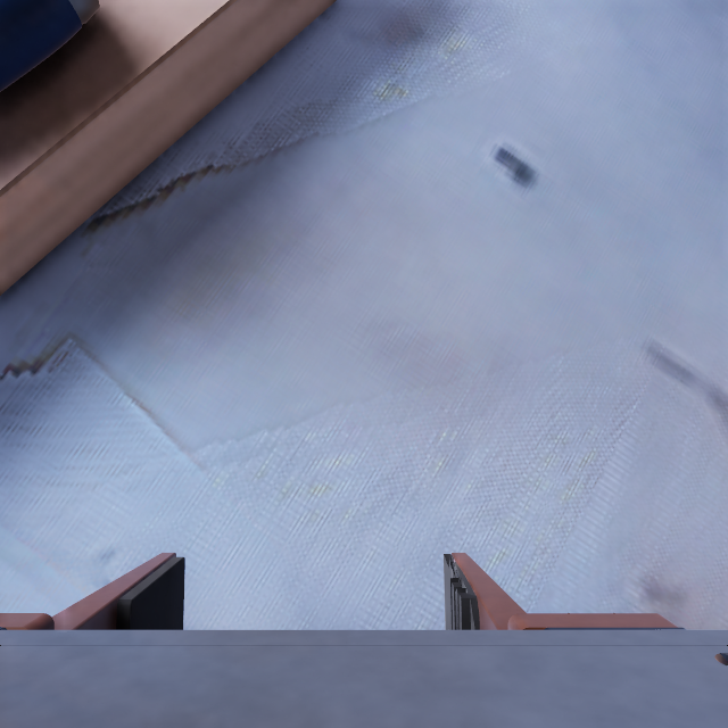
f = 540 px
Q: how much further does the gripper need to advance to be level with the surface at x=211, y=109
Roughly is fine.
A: The surface at x=211, y=109 is 0.05 metres ahead.
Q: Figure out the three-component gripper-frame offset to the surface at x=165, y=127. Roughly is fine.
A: Go 0.06 metres left, 0.16 metres up and 0.04 metres forward.
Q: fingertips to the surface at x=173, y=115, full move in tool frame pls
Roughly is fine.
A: Estimate: 0.06 metres left, 0.16 metres up and 0.03 metres forward.
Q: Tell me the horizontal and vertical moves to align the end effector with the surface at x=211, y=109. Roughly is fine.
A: Needs 0.05 metres left and 0.17 metres up to point at the surface at x=211, y=109.
